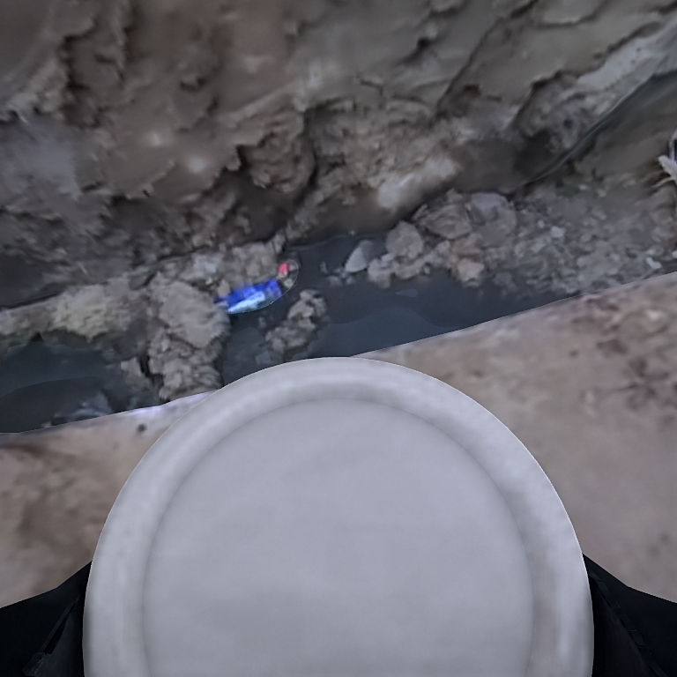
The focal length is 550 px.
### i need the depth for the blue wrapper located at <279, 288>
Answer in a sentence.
The blue wrapper located at <279, 288> has a depth from the camera of 69.3 cm.

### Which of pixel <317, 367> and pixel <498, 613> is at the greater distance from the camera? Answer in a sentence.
Of pixel <317, 367> and pixel <498, 613>, the one farther from the camera is pixel <317, 367>.

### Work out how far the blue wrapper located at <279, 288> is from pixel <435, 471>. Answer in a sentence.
The blue wrapper located at <279, 288> and pixel <435, 471> sit about 60.5 cm from each other.

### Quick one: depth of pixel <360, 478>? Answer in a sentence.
The scene depth at pixel <360, 478> is 10.0 cm.

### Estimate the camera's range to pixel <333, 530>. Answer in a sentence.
From where the picture was taken, pixel <333, 530> is about 9.5 cm away.

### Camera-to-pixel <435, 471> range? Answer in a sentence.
In this image, the depth of pixel <435, 471> is roughly 10.1 cm.

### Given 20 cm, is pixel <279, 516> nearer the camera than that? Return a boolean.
true

